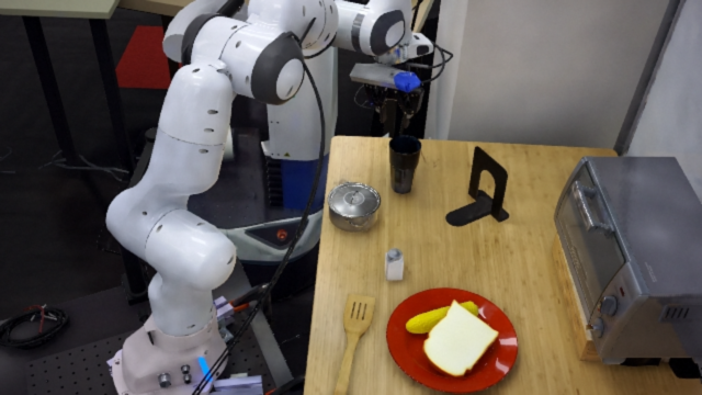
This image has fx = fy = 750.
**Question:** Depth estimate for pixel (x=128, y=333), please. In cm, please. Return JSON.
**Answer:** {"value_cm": 159}

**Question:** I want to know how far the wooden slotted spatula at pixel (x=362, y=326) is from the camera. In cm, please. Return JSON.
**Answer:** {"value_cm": 150}

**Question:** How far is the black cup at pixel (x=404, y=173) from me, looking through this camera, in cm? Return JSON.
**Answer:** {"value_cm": 177}

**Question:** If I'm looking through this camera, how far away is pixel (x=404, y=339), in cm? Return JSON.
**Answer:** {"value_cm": 147}

